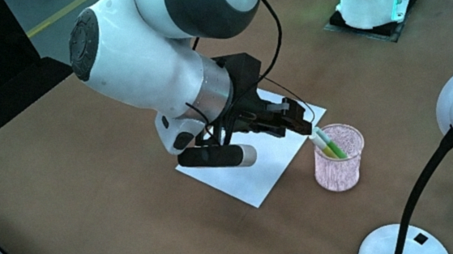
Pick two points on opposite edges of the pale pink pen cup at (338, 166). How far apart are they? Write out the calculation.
Physical size: about 12.9 cm
Opposite edges: (338, 123), (338, 191)
Size in pixels = 191 - 123 = 68 px
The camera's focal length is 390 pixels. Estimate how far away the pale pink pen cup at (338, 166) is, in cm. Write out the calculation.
Distance from the camera = focal length * physical size / size in pixels = 390 * 12.9 / 68 = 74.0 cm
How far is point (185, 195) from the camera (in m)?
0.80
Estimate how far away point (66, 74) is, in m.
1.60
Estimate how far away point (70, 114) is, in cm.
104.3
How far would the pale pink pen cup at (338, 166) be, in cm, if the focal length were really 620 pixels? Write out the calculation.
Distance from the camera = focal length * physical size / size in pixels = 620 * 12.9 / 68 = 117.6 cm
